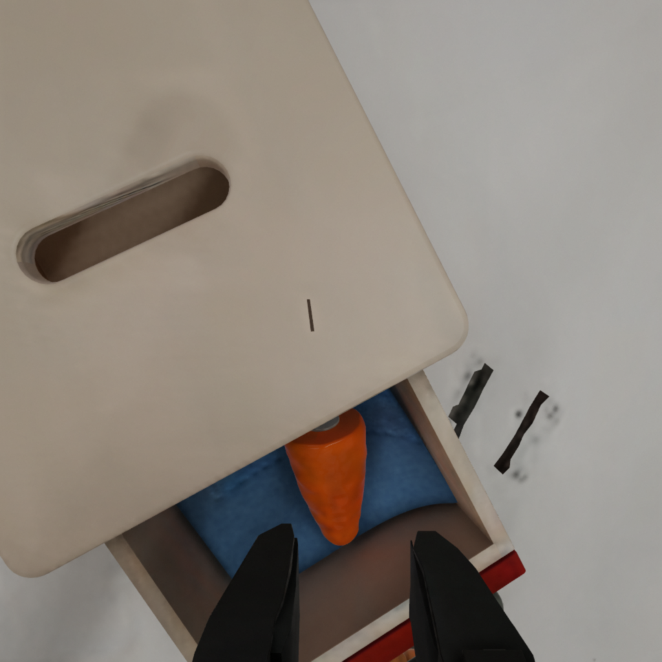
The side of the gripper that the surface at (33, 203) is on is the left.
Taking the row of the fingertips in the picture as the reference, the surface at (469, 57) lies above it.
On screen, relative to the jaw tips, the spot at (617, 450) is higher.
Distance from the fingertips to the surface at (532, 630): 21.2 centimeters.
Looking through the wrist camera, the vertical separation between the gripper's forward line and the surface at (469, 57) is 16.6 centimeters up.
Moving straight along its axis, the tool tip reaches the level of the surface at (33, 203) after 2.9 centimeters.
